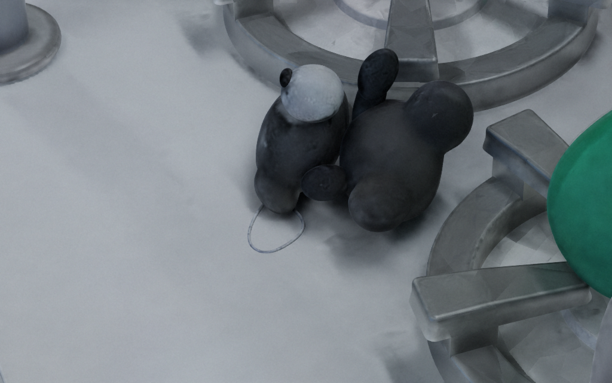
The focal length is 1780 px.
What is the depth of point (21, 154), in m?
0.565
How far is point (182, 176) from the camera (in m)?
0.556
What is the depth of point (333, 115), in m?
0.531
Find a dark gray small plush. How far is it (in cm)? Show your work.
Pixel: (383, 138)
Edges: (256, 163), (472, 123)
Size in the image = sqrt((472 - 256)^2 + (163 - 123)^2) = 220 px
True size: about 6.7 cm
Distance from the camera = focal length * true size / size in the image = 1780 * 6.7 / 220 = 54.2 cm
